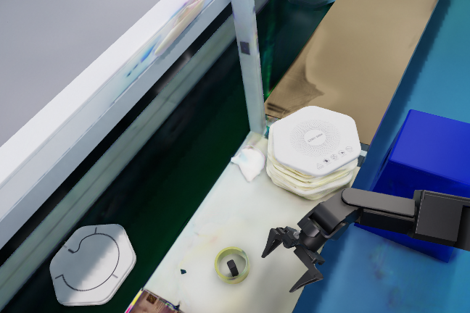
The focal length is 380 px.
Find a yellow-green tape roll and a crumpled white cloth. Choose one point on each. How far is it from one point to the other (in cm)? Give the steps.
Yellow-green tape roll: pixel (217, 263), depth ~ 98.0 cm
Crumpled white cloth: pixel (245, 160), depth ~ 117.8 cm
Difference in the image plane ~ 28.1 cm
Depth difference = 117.8 - 98.0 = 19.8 cm
Distance = sqrt(difference in the image plane**2 + depth difference**2) = sqrt(28.1**2 + 19.8**2) = 34.4 cm
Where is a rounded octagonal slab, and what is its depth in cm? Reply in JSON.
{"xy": [299, 190], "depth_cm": 105.4}
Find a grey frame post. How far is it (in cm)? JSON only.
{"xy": [247, 35], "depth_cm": 96.1}
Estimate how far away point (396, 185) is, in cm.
154.7
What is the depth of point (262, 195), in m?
1.114
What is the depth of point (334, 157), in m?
1.038
